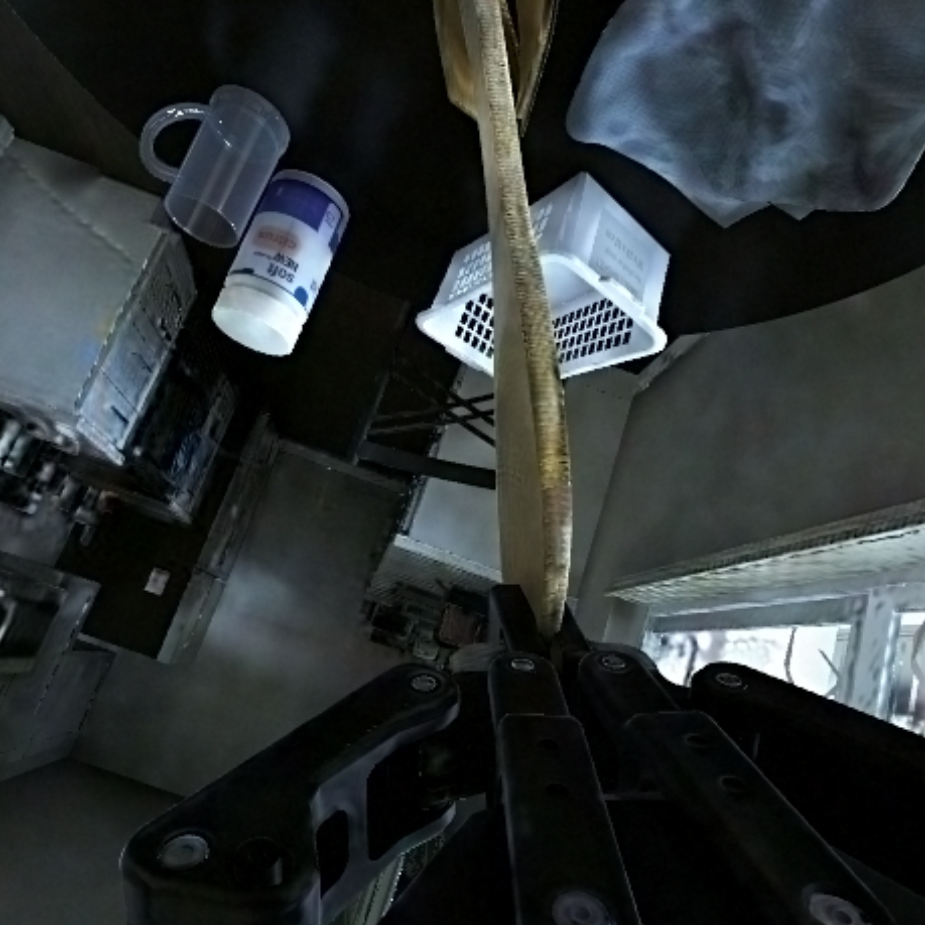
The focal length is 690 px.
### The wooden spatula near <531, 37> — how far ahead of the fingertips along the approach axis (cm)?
Roughly 21.4 centimeters.

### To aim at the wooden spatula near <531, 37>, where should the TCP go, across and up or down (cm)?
3.3 centimeters right, 19.4 centimeters up.

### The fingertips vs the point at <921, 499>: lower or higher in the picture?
Lower.

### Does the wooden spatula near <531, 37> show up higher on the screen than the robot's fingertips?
Yes.

